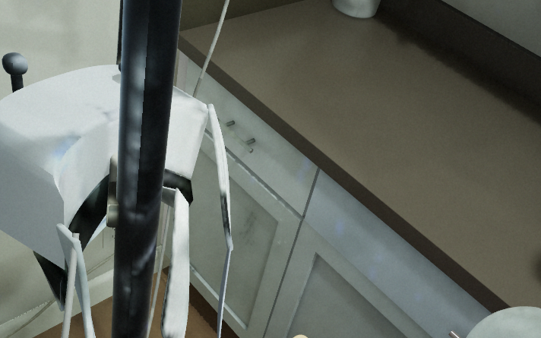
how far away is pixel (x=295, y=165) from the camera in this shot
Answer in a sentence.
In this image, the depth of pixel (x=295, y=165) is roughly 128 cm.

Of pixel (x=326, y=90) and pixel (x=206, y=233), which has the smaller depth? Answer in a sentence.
The nearer to the camera, of pixel (x=326, y=90) and pixel (x=206, y=233), is pixel (x=326, y=90).

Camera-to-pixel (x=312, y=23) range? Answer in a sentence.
The distance from the camera to pixel (x=312, y=23) comes out to 158 cm.

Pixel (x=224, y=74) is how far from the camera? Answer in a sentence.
The camera depth at pixel (x=224, y=74) is 133 cm.

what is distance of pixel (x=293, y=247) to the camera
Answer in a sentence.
Relative to the camera, pixel (x=293, y=247) sits at a depth of 140 cm.

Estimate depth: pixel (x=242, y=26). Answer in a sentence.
The picture puts pixel (x=242, y=26) at a depth of 149 cm.

